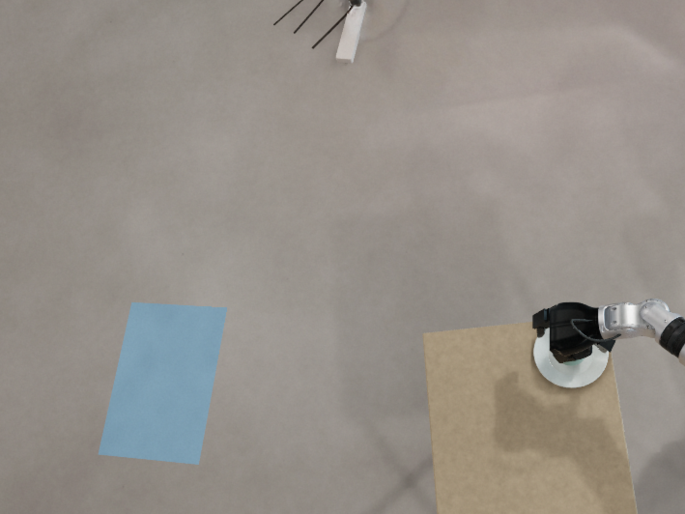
- How far is the spot at <573, 303> located from the spot at <600, 308>? Report lengths in meters. Digits only.
= 0.05
- distance from camera to the spot at <528, 497>? Report lengths in meters. Digits only.
= 1.73
- Which is farther out, the spot at <573, 303> or the spot at <149, 424>?
= spot at <149, 424>
- Depth reading at the spot at <202, 422>? Report lengths in meters. Digits only.
= 2.69
- Camera distance of the spot at <600, 308>? Report lengths in meters. Digits only.
= 1.61
- the spot at <469, 493> or the spot at <213, 328> nearer to camera
= spot at <469, 493>
